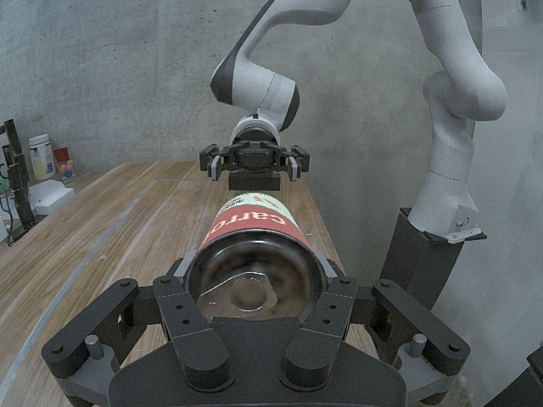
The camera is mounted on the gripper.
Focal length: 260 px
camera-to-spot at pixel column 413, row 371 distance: 6 centimetres
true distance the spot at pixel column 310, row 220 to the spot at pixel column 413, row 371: 52 centimetres
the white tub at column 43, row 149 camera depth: 84 centimetres
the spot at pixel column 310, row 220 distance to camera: 57 centimetres
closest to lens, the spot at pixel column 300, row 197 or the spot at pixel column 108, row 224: the spot at pixel column 108, row 224
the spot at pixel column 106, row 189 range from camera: 70 centimetres
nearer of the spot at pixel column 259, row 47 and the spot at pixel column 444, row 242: the spot at pixel column 444, row 242
